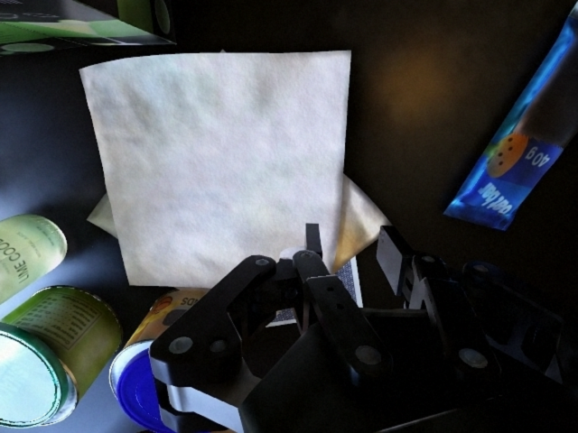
> Pick the farther one: point (310, 112) or the green lidded container at (49, 313).
The green lidded container at (49, 313)
> How far from the camera would you say the napkin at (355, 215) is in m?
Approx. 0.221 m
> Which is the more faraway one, the blue snack packet at (491, 177) or point (298, 355)?
The blue snack packet at (491, 177)
> I want to know how far the blue snack packet at (491, 177) is from the green lidded container at (49, 313). I need it in m.
Approx. 0.329 m
> Point (228, 64) or point (232, 395): which one is farther away from the camera?
Point (228, 64)
> Estimate depth: point (393, 317). I need it in m.
Approx. 0.096 m
